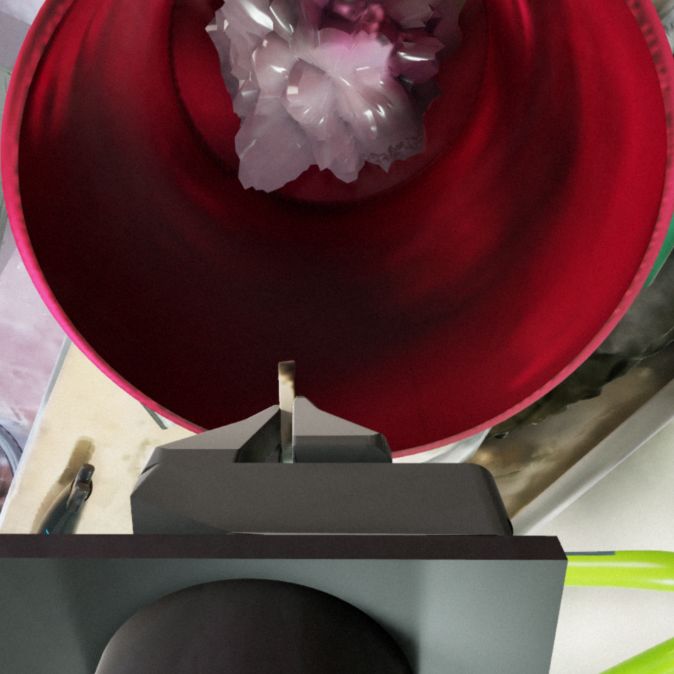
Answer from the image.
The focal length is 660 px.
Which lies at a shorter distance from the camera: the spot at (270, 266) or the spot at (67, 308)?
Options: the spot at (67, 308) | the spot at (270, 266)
the spot at (67, 308)
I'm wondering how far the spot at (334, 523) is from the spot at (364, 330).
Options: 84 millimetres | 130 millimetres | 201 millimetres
201 millimetres
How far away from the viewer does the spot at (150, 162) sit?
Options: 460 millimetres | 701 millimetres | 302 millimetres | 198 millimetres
302 millimetres
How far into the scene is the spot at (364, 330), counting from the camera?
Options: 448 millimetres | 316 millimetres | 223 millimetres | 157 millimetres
316 millimetres
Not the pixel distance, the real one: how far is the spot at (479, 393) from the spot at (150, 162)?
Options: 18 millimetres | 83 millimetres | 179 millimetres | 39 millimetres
179 millimetres
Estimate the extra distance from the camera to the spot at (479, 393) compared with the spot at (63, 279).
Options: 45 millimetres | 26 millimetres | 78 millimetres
45 millimetres
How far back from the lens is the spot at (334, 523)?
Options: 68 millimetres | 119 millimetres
119 millimetres
